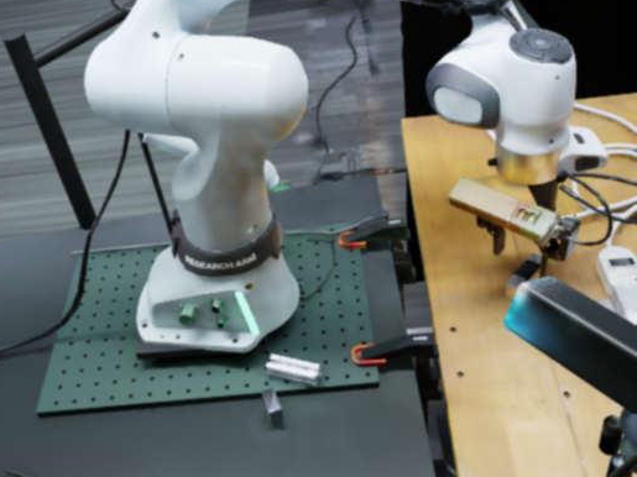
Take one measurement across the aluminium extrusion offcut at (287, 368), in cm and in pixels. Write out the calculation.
True span ≈ 6.7 cm
Endpoints: (267, 364), (320, 376)
Span in the image = sqrt((320 - 267)^2 + (376 - 364)^2) = 54 px
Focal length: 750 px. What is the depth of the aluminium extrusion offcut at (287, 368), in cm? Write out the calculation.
Distance = focal length * true span / span in the image = 750 * 6.7 / 54 = 93.1 cm
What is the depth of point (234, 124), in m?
0.75
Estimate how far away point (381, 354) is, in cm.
92.5
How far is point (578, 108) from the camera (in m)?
1.40
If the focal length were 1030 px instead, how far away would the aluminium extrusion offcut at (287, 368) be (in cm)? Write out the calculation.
Distance = focal length * true span / span in the image = 1030 * 6.7 / 54 = 127.8 cm
